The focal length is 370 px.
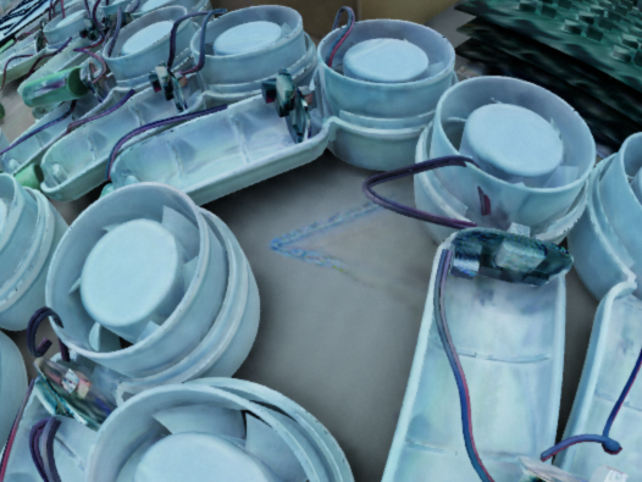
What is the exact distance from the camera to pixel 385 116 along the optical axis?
0.094m

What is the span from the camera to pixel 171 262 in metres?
0.070

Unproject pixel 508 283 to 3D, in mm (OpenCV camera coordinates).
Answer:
(43, 11, 79)

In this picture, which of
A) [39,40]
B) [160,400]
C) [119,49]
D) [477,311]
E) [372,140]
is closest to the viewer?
[160,400]

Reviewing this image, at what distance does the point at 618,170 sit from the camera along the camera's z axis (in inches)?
2.60

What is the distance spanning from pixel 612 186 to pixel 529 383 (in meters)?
0.050

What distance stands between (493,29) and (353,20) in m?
0.065

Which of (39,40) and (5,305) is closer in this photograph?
(5,305)

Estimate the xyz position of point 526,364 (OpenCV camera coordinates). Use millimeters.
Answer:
(43, 27, 68)

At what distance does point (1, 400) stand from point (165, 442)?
0.214ft

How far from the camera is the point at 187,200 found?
0.239 ft

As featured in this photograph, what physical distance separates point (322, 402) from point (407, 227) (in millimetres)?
51

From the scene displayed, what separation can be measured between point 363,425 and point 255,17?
142mm

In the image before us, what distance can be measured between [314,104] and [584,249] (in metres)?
0.090

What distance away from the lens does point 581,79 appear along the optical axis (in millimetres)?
98

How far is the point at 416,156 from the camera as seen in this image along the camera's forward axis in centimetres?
8.9

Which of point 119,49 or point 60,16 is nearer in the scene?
point 119,49

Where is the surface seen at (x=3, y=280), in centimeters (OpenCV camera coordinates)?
(-9.1, 1.4, 8.0)

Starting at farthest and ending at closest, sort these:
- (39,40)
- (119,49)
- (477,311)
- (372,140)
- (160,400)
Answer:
(39,40) → (119,49) → (372,140) → (477,311) → (160,400)

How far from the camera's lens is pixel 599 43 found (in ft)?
0.315

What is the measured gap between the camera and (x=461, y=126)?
98mm

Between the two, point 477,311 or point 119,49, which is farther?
point 119,49

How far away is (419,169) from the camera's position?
0.072 m
